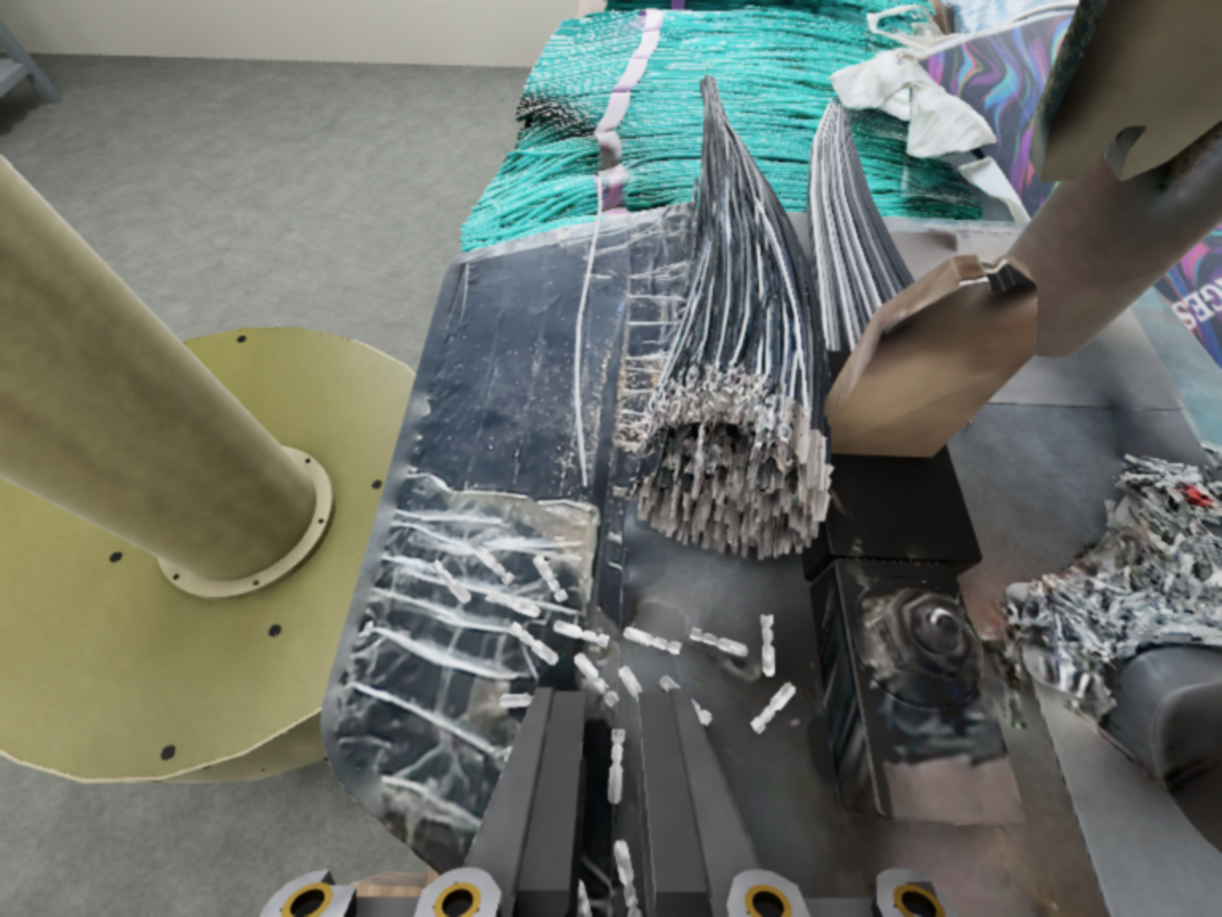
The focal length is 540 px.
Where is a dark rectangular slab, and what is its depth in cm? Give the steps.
Pixel: (522, 444)
Endpoints: (372, 526), (622, 557)
Size in pixels = √((622 - 372)² + (557 - 526)²) = 252 px
Actual size ≈ 8.1 cm
Depth = focal length · actual size / size in pixels = 540 · 8.1 / 252 = 17.4 cm
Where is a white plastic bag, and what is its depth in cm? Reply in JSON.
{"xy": [872, 86], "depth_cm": 31.9}
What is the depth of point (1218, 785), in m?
0.128
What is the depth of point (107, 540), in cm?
62.3
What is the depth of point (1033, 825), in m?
0.136
